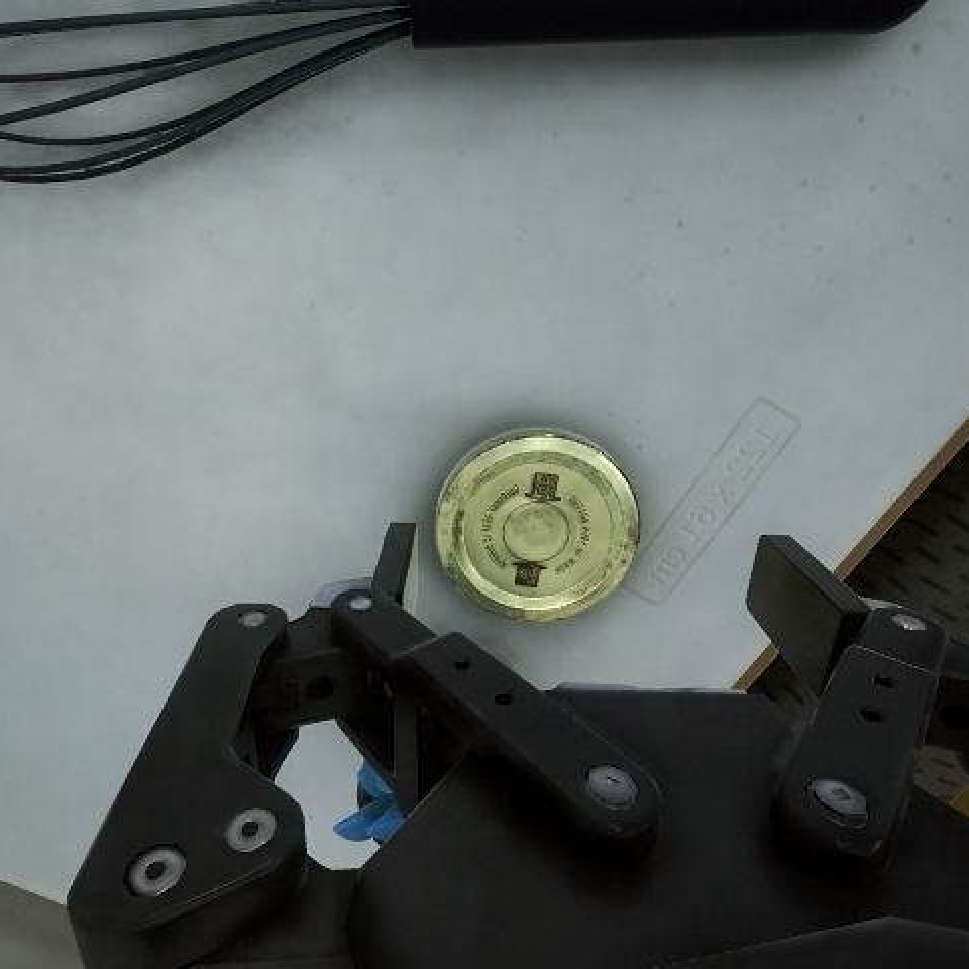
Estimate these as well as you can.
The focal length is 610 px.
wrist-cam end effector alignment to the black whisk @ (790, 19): right 4.2 centimetres, then up 12.4 centimetres
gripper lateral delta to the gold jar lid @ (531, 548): left 0.9 centimetres
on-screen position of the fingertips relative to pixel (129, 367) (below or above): below
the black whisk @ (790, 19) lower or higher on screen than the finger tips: higher
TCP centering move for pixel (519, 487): left 1.4 centimetres, then up 0.6 centimetres
